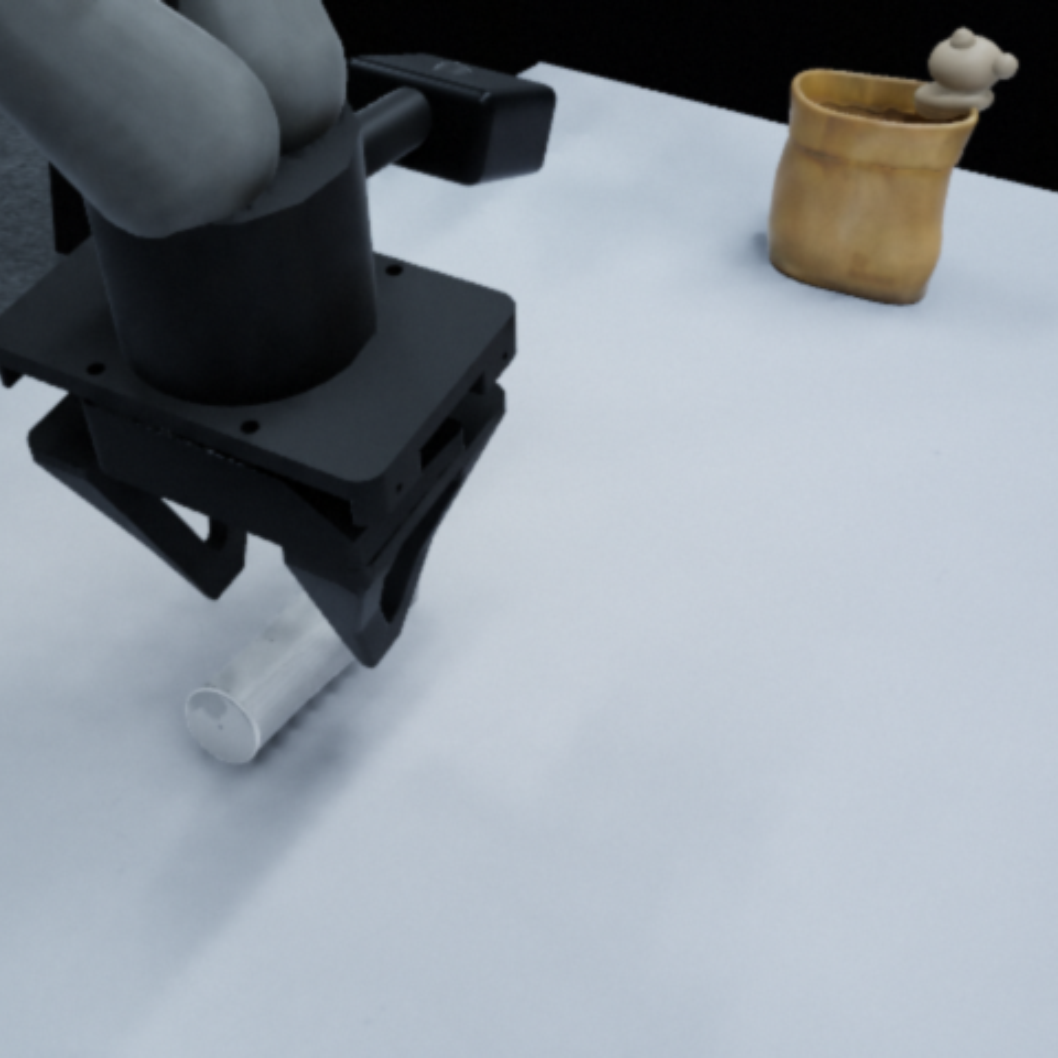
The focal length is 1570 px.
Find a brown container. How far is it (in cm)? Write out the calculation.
Position in the image: (854, 173)
Endpoints: (789, 118), (949, 183)
Size in the image = √((949 − 789)² + (183 − 118)²) = 173 px
Actual size ≈ 7.0 cm
Depth = focal length × actual size ÷ size in the image = 1570 × 7.0 ÷ 173 = 63.5 cm
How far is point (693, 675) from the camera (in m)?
0.447
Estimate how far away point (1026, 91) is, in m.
1.748
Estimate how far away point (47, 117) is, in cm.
27.4
